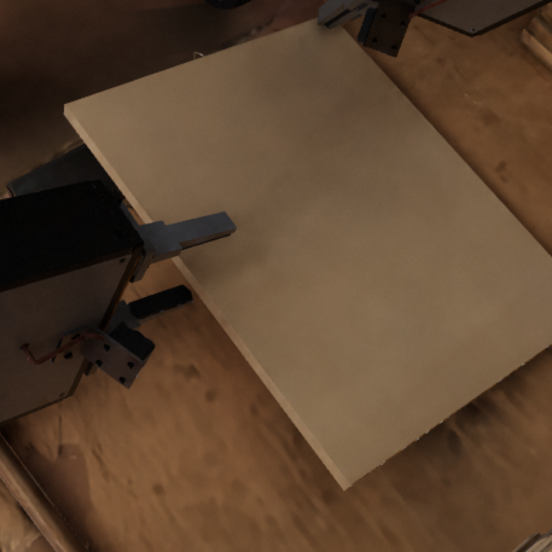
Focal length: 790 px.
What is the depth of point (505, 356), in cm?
52.6
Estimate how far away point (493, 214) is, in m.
0.584
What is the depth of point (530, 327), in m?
0.543
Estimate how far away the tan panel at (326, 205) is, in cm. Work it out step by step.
True size ~ 31.7 cm
Edge pixels: (213, 53), (472, 400)
Size in the image = sqrt((472 - 213)**2 + (400 - 53)**2) = 433 px
Distance = focal length * true size / size in the image = 790 * 31.7 / 433 = 57.8 cm
